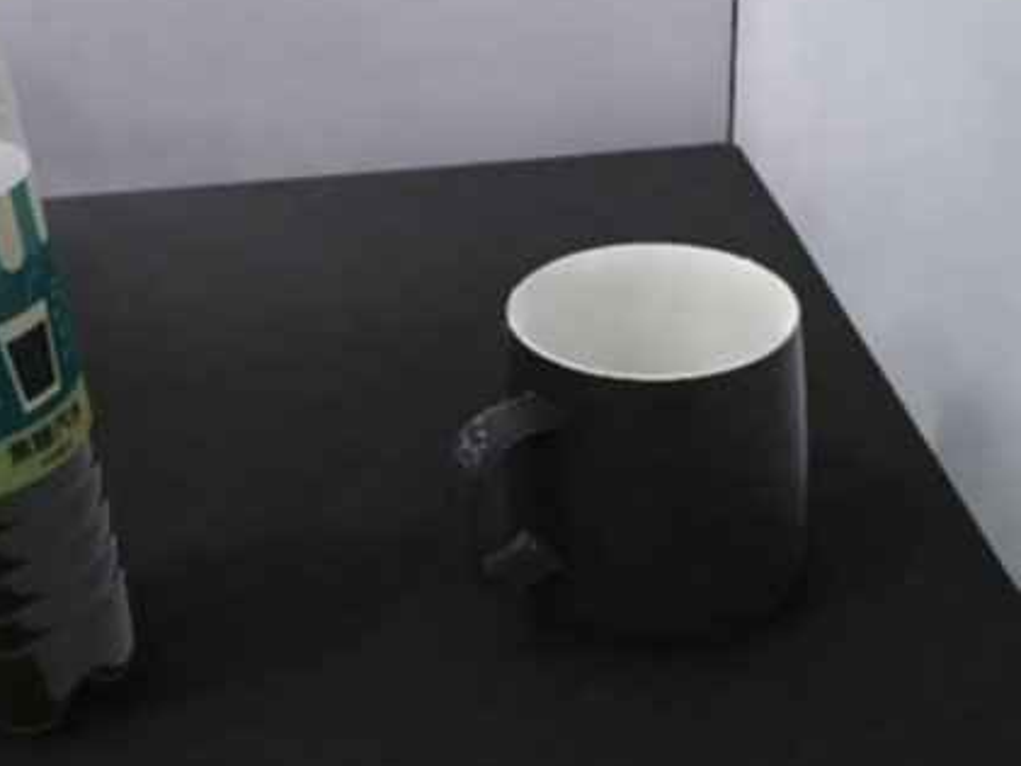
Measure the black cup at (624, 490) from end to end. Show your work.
Actual size ~ 12.1 cm
Edges: (624, 244), (624, 641)
Size in the image = 641 - 244 = 397 px
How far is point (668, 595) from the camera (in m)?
0.354
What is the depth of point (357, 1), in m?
0.703
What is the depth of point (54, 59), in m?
0.731
